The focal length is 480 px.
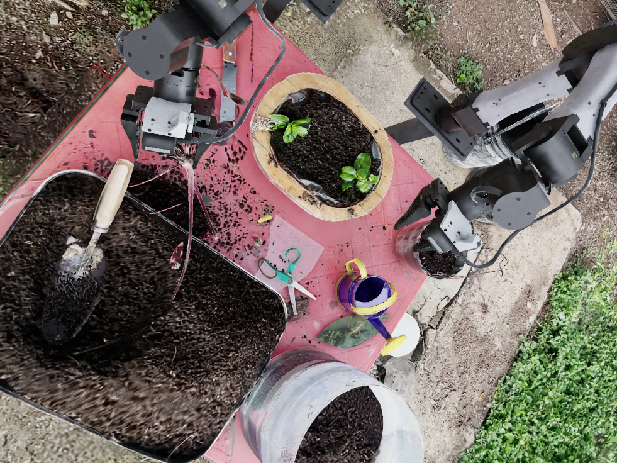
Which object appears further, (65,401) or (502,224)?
(65,401)

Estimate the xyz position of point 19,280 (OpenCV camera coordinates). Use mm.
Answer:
(-456, 77, 770)

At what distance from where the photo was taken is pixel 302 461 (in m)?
0.87

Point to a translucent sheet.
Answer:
(314, 250)

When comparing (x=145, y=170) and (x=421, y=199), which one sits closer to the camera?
(x=421, y=199)

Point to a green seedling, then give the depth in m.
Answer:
(348, 177), 0.931 m

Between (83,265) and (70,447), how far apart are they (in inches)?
39.54

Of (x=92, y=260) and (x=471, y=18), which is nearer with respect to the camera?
(x=92, y=260)

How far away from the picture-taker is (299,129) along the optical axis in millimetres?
879

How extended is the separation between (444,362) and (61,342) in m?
1.63

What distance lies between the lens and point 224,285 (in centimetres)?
84.4

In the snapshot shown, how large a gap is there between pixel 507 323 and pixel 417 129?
1.36 metres

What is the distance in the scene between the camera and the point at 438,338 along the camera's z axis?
78.76 inches

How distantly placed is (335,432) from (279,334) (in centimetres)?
20.3

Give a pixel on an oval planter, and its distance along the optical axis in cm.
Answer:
[309, 165], 92.3 cm

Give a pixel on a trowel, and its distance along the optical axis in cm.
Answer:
(104, 217), 77.5 cm

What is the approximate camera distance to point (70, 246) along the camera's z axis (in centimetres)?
81.6

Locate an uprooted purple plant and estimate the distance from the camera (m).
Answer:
[182,159], 0.718 m

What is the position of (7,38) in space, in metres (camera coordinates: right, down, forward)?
(-0.882, -0.567, 1.427)

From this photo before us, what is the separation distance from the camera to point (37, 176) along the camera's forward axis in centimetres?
83.9

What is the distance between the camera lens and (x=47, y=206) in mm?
767

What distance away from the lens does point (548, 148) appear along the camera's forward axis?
0.64 meters
